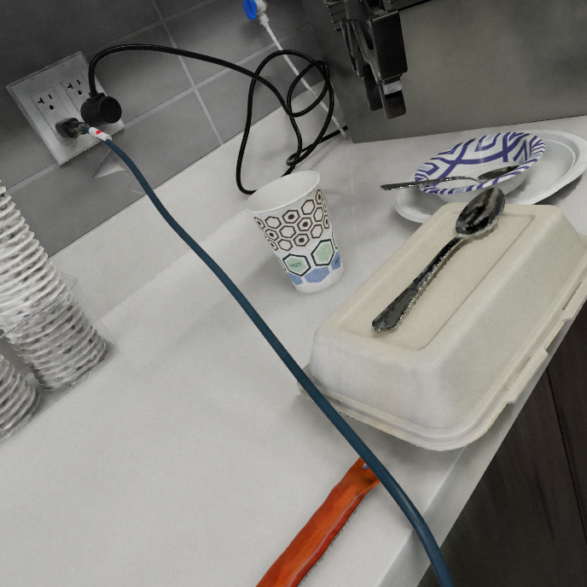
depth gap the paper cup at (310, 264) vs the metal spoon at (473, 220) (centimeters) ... 14.5
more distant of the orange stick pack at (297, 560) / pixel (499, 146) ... pixel (499, 146)
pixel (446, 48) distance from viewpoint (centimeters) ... 77.0
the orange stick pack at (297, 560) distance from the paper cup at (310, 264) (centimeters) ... 32.0
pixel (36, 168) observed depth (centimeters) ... 72.9
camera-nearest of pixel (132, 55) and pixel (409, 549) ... pixel (409, 549)
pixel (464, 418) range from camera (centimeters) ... 33.4
